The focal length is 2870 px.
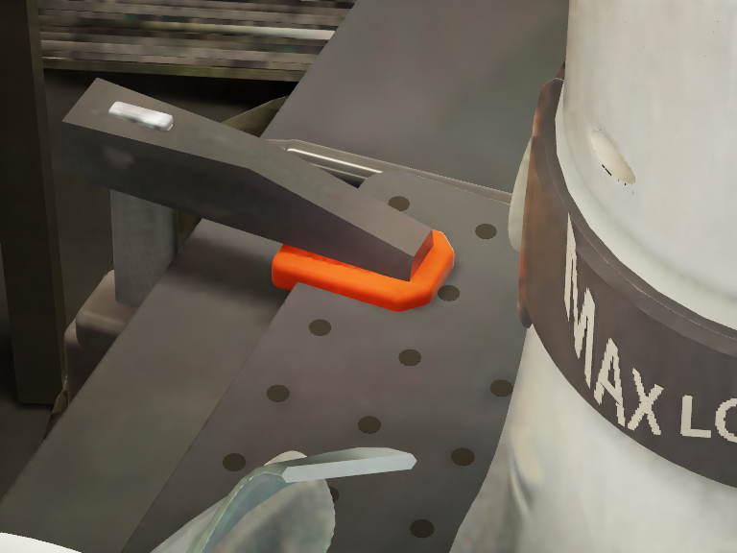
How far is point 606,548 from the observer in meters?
0.538

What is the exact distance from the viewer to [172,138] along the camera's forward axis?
2.494 ft

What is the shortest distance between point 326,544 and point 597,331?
7.9 cm

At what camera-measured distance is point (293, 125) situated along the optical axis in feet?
2.727

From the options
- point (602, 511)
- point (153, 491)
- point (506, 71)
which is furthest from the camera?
point (506, 71)

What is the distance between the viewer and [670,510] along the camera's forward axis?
1.732 feet

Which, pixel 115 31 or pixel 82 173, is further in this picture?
pixel 115 31

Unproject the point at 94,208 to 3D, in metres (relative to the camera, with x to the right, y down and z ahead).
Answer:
(-0.191, -0.047, 2.003)

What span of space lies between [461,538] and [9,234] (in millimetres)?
1145

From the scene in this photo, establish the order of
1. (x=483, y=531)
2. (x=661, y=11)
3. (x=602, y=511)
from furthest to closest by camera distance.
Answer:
(x=483, y=531)
(x=602, y=511)
(x=661, y=11)

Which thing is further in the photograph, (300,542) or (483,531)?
(483,531)

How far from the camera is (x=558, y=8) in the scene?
2.849 feet

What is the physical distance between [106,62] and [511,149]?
1284mm

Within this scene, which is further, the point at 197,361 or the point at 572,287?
the point at 197,361

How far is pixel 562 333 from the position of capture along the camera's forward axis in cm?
53.0

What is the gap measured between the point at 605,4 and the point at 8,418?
141.2 centimetres

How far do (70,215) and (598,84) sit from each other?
1517 millimetres

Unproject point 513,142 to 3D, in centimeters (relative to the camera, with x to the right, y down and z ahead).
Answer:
(4.2, -3.9, 82.7)

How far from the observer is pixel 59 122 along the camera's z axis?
2066 millimetres

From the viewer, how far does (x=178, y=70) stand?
208.1 cm

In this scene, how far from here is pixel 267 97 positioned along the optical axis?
2.084 metres

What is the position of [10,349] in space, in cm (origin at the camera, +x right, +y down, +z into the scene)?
(-23.8, 4.9, 190.8)

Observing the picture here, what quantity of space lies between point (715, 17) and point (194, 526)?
0.542ft
